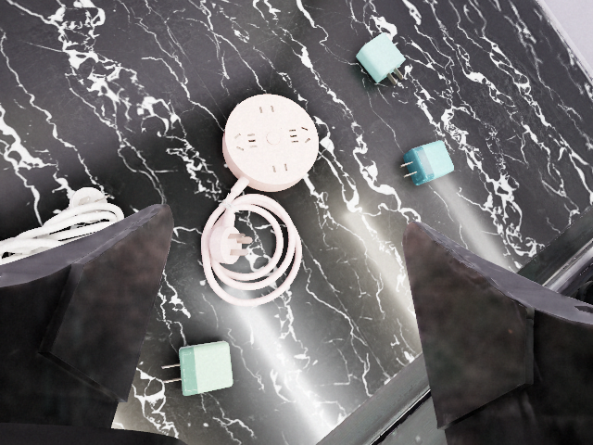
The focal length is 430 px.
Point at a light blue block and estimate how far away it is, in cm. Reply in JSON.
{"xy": [425, 156], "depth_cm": 49.6}
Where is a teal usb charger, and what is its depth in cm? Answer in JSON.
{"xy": [382, 52], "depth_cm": 50.9}
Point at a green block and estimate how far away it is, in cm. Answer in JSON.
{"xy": [206, 367], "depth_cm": 38.6}
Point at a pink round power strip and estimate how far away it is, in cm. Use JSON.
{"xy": [274, 162], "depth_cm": 44.2}
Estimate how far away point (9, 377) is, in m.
0.07
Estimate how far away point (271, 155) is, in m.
0.44
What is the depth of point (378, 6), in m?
0.56
